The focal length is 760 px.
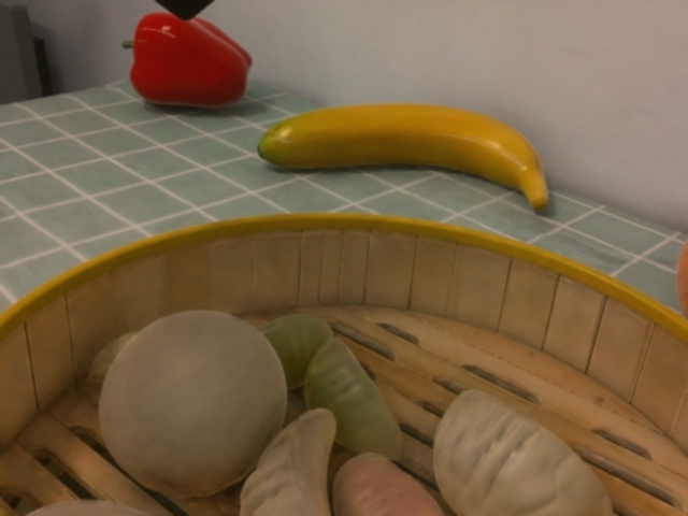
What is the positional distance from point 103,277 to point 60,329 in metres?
0.021

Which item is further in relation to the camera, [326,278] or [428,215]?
[428,215]

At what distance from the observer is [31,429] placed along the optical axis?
22.8 centimetres

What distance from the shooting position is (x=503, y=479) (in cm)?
19.5

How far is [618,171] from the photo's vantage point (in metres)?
0.470

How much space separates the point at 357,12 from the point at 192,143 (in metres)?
0.163

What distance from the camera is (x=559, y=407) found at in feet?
0.834

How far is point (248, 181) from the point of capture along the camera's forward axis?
1.540ft

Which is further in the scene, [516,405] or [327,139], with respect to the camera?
[327,139]

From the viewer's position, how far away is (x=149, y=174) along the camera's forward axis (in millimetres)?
467

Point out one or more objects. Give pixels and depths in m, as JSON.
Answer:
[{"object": "yellow banana", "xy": [406, 124], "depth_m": 0.488}, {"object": "red bell pepper", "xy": [163, 76], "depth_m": 0.545}, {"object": "cream curved dumpling", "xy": [294, 483], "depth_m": 0.180}, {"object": "smooth round bun", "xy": [214, 388], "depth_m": 0.191}]

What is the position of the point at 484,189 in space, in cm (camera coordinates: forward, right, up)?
(48.4, 8.9, 4.3)

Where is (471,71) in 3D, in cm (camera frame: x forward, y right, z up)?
(52.0, 8.7, 12.7)

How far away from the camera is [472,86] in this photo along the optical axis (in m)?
0.523

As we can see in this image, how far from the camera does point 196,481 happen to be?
0.194 meters

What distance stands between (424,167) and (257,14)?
235 millimetres

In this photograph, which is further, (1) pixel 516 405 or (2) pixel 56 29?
(2) pixel 56 29

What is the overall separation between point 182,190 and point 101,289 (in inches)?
8.30
